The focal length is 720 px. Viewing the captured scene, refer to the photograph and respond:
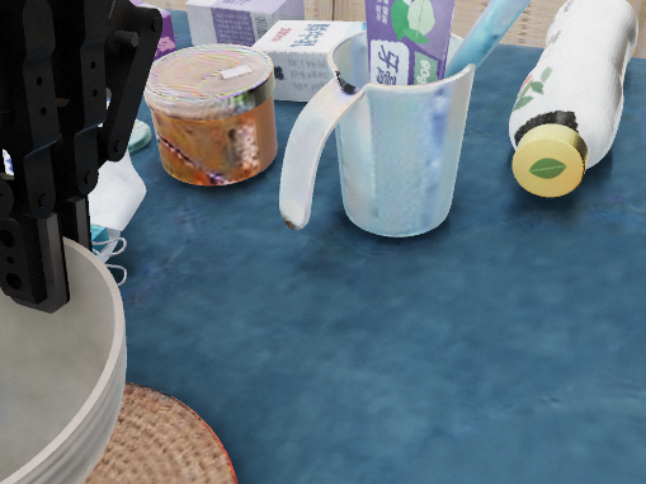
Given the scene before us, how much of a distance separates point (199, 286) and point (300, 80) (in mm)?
218

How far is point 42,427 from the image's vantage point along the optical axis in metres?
0.246

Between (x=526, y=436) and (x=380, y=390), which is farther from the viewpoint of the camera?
(x=380, y=390)

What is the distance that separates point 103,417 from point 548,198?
0.326 metres

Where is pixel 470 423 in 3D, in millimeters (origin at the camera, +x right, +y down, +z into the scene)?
(65, 80, 317)

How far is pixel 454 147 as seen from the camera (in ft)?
1.283

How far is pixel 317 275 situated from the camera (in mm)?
399

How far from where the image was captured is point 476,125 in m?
0.521

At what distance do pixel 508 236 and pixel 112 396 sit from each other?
0.907 ft

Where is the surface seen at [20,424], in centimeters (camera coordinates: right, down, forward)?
(-10.6, 6.4, 24.8)

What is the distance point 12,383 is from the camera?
0.259 metres

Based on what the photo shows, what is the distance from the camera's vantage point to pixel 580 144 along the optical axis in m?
0.409

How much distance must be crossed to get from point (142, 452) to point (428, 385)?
13.2cm

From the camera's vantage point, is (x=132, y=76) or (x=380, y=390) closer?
(x=132, y=76)

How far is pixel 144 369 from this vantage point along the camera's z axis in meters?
0.349

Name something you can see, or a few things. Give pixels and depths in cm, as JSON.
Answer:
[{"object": "light blue cup", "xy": [385, 196], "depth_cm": 39.7}, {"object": "white bottle", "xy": [585, 65], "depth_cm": 44.7}, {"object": "purple toothpaste tube", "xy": [420, 40], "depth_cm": 34.9}, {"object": "orange-brown jar", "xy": [197, 163], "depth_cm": 45.8}, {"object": "blue toothbrush", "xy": [490, 26], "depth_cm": 35.1}]

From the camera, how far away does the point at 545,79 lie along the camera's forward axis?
0.443 m

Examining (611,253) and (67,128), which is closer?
(67,128)
